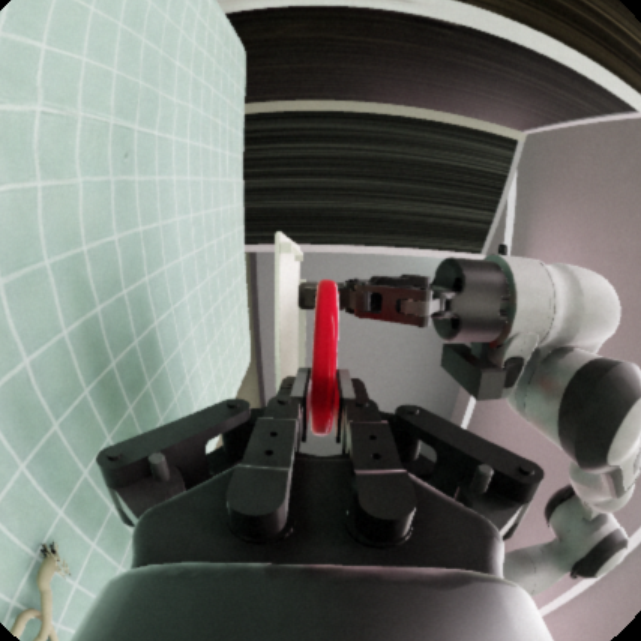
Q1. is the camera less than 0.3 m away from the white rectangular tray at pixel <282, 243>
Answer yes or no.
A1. Yes

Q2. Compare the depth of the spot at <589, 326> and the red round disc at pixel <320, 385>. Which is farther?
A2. The spot at <589, 326> is further away.

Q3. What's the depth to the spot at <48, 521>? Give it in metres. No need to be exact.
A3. It's roughly 0.10 m from the lens.

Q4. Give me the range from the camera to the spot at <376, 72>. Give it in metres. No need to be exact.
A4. Roughly 0.64 m from the viewpoint.

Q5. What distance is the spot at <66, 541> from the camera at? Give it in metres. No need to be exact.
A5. Depth: 0.11 m.

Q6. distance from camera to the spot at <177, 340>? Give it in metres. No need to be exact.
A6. Somewhere near 0.32 m.

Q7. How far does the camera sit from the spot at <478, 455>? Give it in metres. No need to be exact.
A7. It's roughly 0.07 m from the lens.

